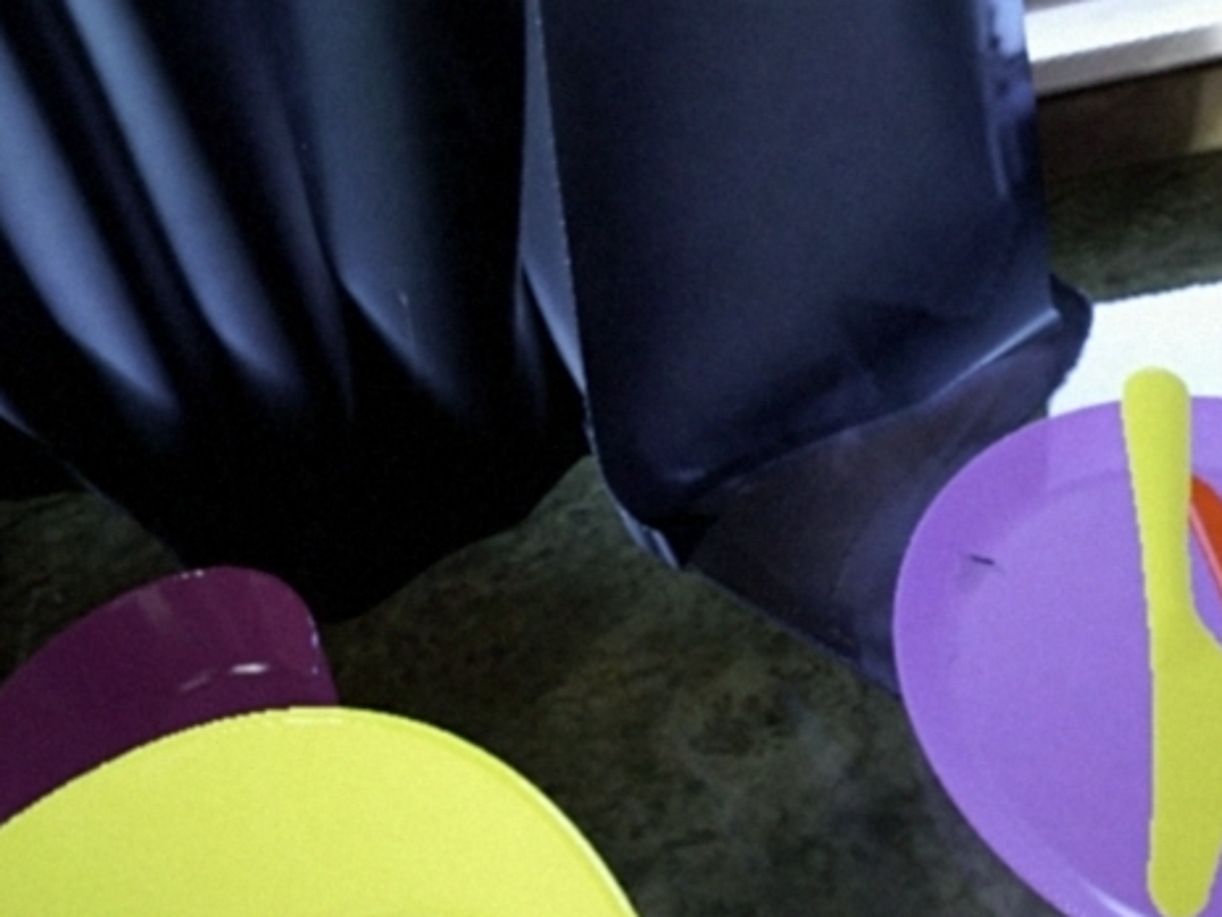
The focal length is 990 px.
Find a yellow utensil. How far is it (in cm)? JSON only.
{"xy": [1181, 794], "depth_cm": 25.9}
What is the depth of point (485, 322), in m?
0.383
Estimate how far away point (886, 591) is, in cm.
33.2
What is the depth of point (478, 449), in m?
0.406
